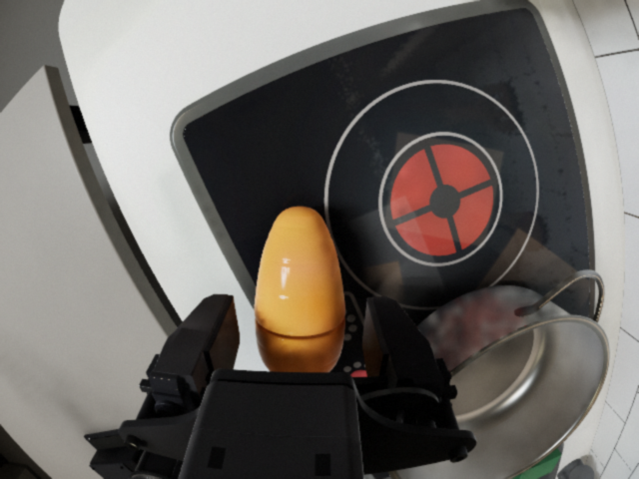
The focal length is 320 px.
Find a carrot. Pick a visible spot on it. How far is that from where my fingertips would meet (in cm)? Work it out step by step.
Where the fingertips would meet: pixel (300, 317), depth ~ 12.9 cm
Carrot: pixel (303, 275), depth ~ 10.8 cm
Forward = object depth - fingertip depth = 10.8 - 12.9 = -2.1 cm
Right of the fingertips ~ 0.2 cm
Down from the fingertips ~ -1.9 cm
Straight-line distance = sqrt(forward**2 + right**2 + down**2) = sqrt((-2.1)**2 + 0.2**2 + (-1.9)**2) = 2.8 cm
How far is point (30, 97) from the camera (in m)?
0.21
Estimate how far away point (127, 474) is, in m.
0.31
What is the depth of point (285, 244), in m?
0.11
